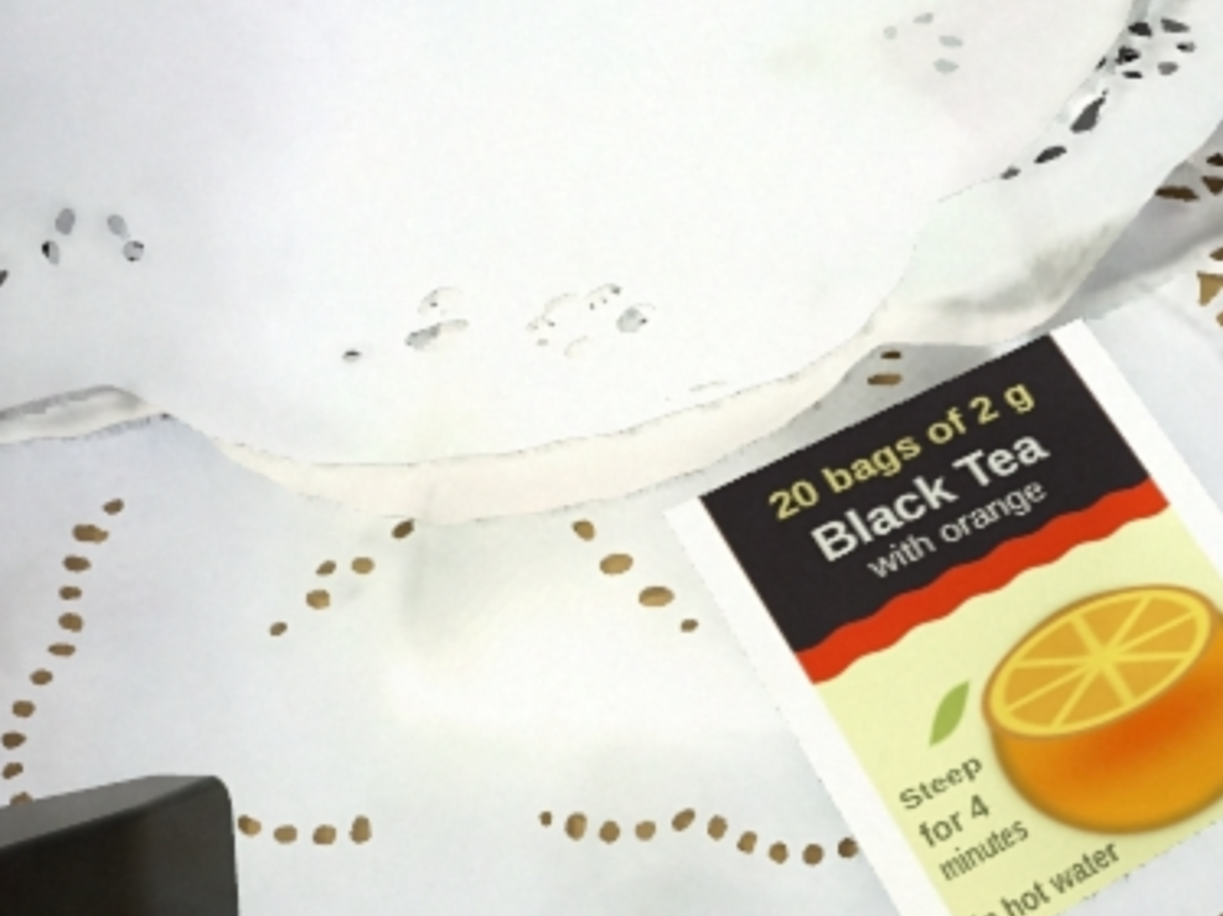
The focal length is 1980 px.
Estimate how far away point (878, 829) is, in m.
0.20
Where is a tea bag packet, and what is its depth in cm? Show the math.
Position in the image: (1022, 555)
Opposite edges: (802, 748), (1214, 505)
Apparent size = sqrt((1214 - 802)^2 + (748 - 505)^2) = 478 px
Physical size: about 5.5 cm
Depth = focal length * physical size / apparent size = 1980 * 5.5 / 478 = 22.8 cm
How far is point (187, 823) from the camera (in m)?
0.11
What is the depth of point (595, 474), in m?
0.23
